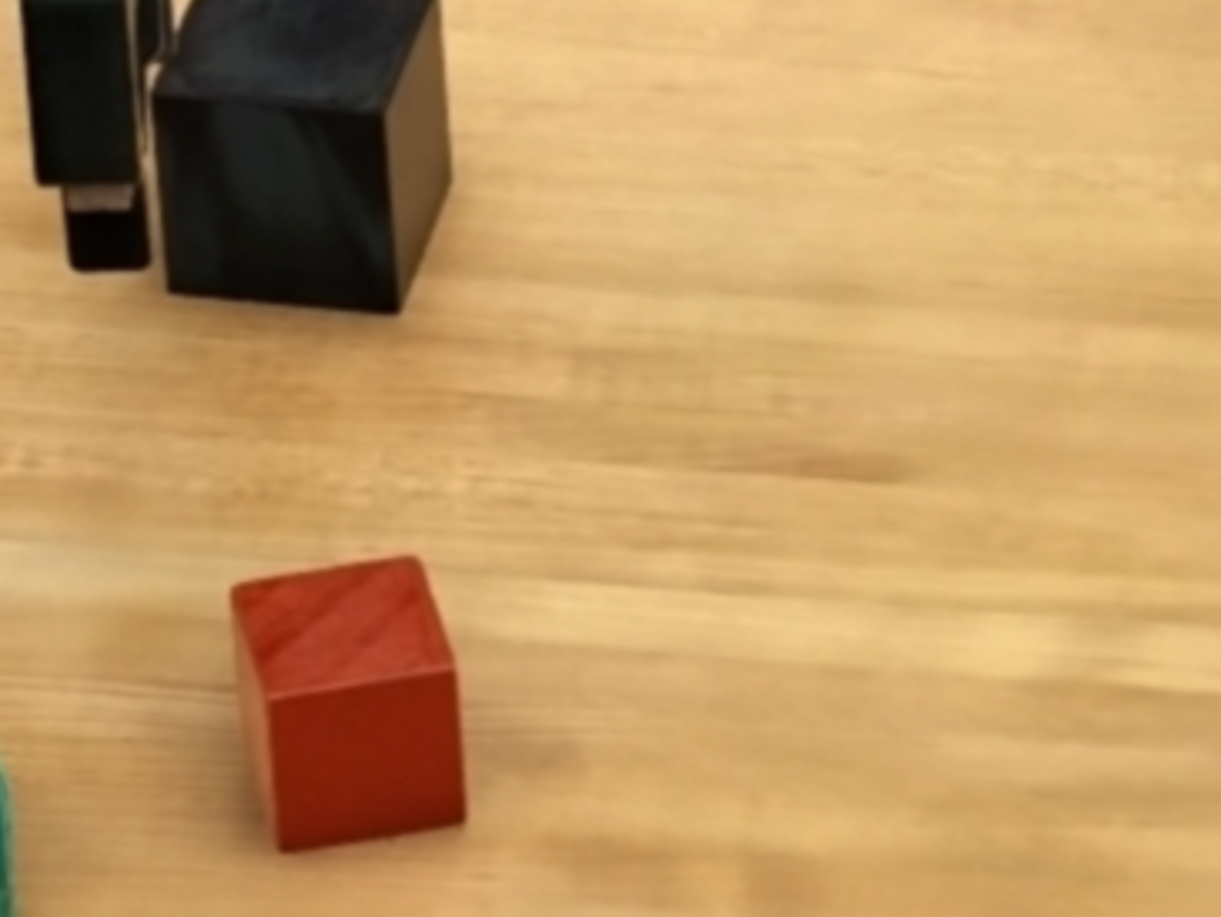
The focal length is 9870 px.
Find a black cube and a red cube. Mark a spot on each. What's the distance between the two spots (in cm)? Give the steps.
Black cube: at (292, 78), depth: about 267.6 cm
Red cube: at (346, 761), depth: about 248.9 cm
Offset in the image plane: about 17.0 cm
Depth offset = 267.6 - 248.9 = 18.7 cm
Distance = sqrt(offset in the image plane^2 + depth offset^2) = sqrt(17.0^2 + 18.7^2) = 25.3 cm
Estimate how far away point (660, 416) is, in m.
2.65
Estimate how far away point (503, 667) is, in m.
2.56
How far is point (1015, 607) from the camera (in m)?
2.57
